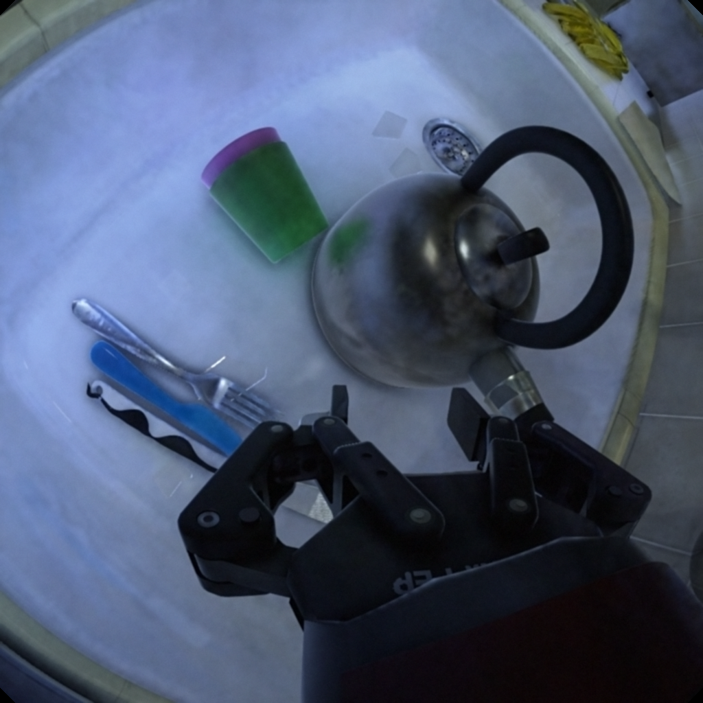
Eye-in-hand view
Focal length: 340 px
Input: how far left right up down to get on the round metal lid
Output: Just 0.061 m to the right and 0.077 m up.
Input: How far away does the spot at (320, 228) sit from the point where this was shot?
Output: 0.248 m from the camera.
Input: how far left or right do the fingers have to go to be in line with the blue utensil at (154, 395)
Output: About 0.181 m to the left, I think.
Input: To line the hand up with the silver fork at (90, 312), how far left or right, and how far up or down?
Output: Just 0.243 m to the left and 0.041 m up.
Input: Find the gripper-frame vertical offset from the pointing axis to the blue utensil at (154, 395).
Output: The TCP, moving up or down in the tool frame to center on the blue utensil at (154, 395), needs to go 0.028 m down.
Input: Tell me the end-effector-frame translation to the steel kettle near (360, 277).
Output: The TCP reaches the steel kettle near (360, 277) after a tool-frame translation of 0.015 m to the left, 0.058 m up and 0.068 m forward.
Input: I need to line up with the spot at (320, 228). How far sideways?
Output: Should be 0.043 m to the left.
